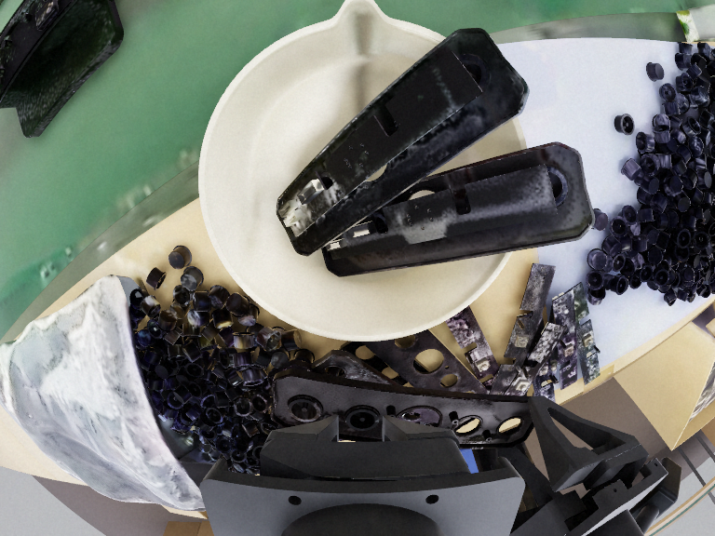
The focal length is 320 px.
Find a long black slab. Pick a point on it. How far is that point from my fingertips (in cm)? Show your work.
Where the fingertips would meet: pixel (360, 424), depth ≈ 17.8 cm
Long black slab: pixel (493, 204), depth ≈ 15.0 cm
Ahead = object depth - fingertip depth = 15.0 - 17.8 = -2.8 cm
Right of the fingertips ≈ 6.7 cm
Down from the fingertips ≈ -12.6 cm
Straight-line distance = √(ahead² + right² + down²) = √((-2.8)² + 6.7² + (-12.6)²) = 14.5 cm
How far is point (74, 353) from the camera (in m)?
0.230
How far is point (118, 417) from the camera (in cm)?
22.3
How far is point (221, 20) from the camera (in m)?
0.185
